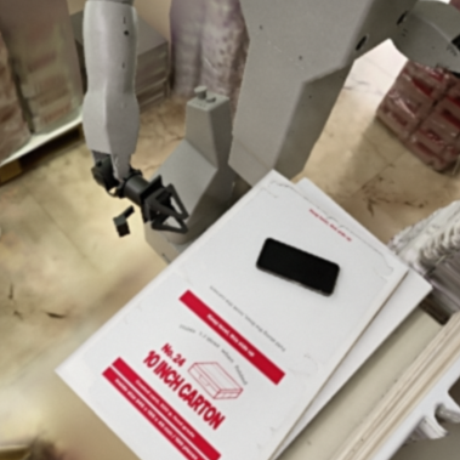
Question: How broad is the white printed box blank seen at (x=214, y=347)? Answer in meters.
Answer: 0.341 metres

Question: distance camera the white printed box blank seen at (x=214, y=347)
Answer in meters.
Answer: 0.795 metres

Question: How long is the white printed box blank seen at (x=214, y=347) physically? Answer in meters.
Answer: 0.614 metres

